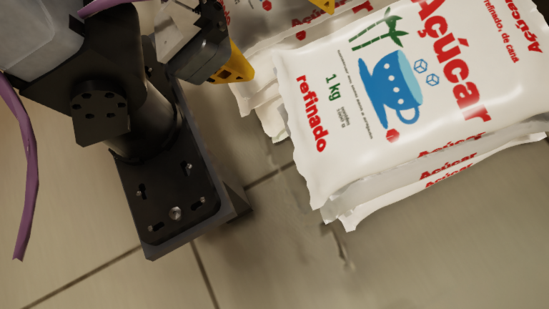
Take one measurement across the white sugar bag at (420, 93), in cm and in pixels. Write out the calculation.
Physical span ≈ 14.1 cm
Opposite edges: (385, 7), (442, 148)
Span in the image = sqrt((442 - 385)^2 + (148 - 7)^2) = 152 px
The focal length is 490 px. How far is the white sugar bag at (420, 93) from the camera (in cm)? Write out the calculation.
Depth = focal length * physical span / span in the image = 490 * 14.1 / 152 = 45.5 cm
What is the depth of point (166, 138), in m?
0.41
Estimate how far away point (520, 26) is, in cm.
40.9
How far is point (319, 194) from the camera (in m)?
0.44
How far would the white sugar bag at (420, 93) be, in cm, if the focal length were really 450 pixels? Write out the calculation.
Depth = focal length * physical span / span in the image = 450 * 14.1 / 152 = 41.7 cm
